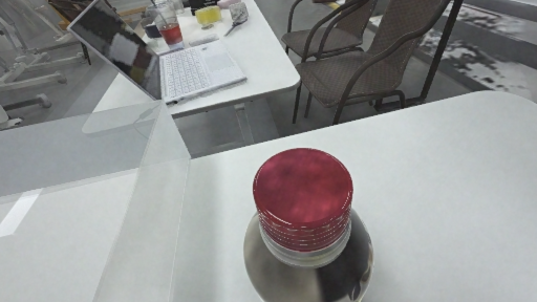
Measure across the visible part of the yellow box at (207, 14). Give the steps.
Real span ≈ 12.5 cm
Edges: (196, 18), (221, 11)
Span in pixels = √((221 - 196)² + (18 - 11)²) = 26 px
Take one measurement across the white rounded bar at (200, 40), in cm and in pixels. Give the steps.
Real span ≈ 11.8 cm
Edges: (189, 44), (219, 35)
Span in pixels = √((219 - 189)² + (44 - 35)²) = 31 px
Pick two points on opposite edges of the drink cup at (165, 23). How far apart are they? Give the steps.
Real span ≈ 8.2 cm
Edges: (156, 26), (178, 20)
Span in pixels = √((178 - 156)² + (26 - 20)²) = 23 px
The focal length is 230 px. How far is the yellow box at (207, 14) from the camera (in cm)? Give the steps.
Distance from the camera = focal length × real span / span in pixels = 230 × 12.5 / 26 = 110.6 cm
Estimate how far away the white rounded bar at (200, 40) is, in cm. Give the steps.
Distance from the camera = focal length × real span / span in pixels = 230 × 11.8 / 31 = 87.5 cm
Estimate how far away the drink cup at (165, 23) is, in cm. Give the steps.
Distance from the camera = focal length × real span / span in pixels = 230 × 8.2 / 23 = 82.0 cm
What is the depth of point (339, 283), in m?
0.09
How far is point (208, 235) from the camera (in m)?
0.22
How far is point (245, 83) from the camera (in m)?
0.64
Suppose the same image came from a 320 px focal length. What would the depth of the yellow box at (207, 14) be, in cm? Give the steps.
Distance from the camera = focal length × real span / span in pixels = 320 × 12.5 / 26 = 153.8 cm
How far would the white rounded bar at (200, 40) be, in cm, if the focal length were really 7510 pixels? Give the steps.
Distance from the camera = focal length × real span / span in pixels = 7510 × 11.8 / 31 = 2858.6 cm
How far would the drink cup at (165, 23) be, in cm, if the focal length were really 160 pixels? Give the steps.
Distance from the camera = focal length × real span / span in pixels = 160 × 8.2 / 23 = 57.0 cm
